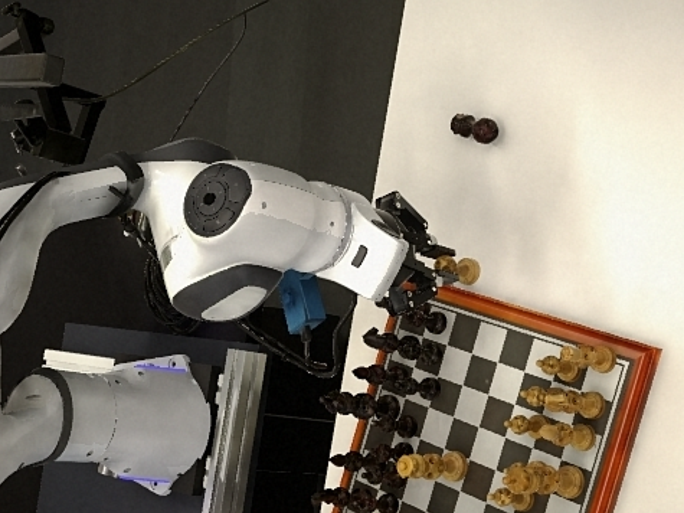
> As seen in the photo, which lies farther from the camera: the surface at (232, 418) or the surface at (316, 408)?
The surface at (316, 408)
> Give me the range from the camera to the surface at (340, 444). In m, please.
Approx. 1.60 metres
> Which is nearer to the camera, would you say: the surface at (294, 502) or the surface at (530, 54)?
The surface at (530, 54)
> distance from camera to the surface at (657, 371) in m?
Approx. 1.32 metres
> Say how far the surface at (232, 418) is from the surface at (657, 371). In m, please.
Approx. 0.56 metres
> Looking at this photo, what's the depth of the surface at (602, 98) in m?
Approx. 1.43 metres
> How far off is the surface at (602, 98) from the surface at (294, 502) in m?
Approx. 1.25 metres
